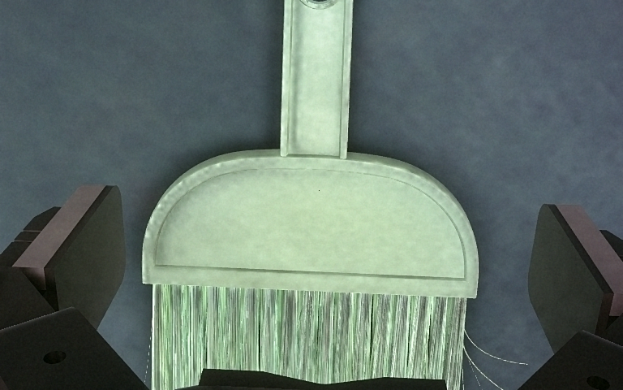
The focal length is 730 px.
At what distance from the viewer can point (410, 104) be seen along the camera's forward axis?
0.239 metres

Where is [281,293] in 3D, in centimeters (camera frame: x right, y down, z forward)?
(-1.1, 3.6, 26.6)

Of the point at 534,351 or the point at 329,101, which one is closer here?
the point at 329,101

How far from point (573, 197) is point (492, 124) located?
0.040 meters

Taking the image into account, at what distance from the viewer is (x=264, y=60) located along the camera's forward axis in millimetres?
234

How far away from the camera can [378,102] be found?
239 millimetres

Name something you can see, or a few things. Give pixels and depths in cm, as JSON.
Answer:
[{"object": "green brush", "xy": [242, 214], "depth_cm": 24.8}]

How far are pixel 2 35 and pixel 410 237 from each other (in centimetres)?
14.9

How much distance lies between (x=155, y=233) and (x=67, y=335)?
16.6 centimetres

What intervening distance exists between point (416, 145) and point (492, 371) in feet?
0.322

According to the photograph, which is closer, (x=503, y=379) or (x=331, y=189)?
(x=331, y=189)

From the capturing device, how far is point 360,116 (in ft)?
0.790

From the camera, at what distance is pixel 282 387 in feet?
0.297

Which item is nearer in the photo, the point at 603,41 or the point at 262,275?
the point at 603,41

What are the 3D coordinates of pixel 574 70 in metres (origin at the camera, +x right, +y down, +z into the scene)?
(0.084, -0.040, 0.232)

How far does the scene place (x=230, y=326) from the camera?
26.9cm

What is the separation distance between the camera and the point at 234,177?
0.243 meters

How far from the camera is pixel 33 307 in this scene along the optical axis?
4.00 inches
